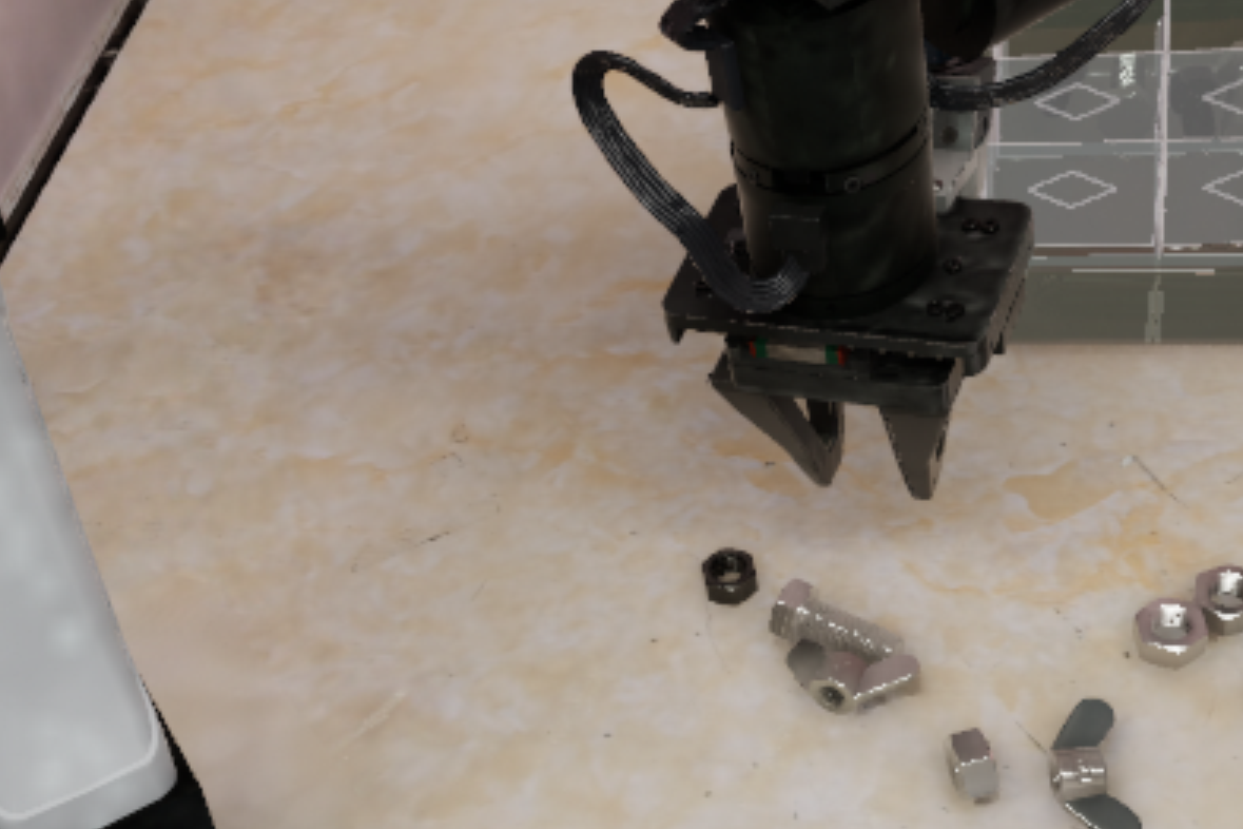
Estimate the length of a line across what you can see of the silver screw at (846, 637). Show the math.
True size: about 4.8 cm
Endpoints: (775, 601), (888, 658)
Size in pixels = sqrt((888 - 775)^2 + (658 - 601)^2) = 127 px
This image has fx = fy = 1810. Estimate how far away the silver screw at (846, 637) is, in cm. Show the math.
Depth = focal length * true size / size in pixels = 1810 * 4.8 / 127 = 68.4 cm
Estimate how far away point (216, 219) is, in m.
0.96
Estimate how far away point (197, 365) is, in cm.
88.5
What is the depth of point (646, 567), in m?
0.75
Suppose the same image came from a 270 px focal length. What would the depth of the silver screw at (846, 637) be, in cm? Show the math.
Depth = focal length * true size / size in pixels = 270 * 4.8 / 127 = 10.2 cm
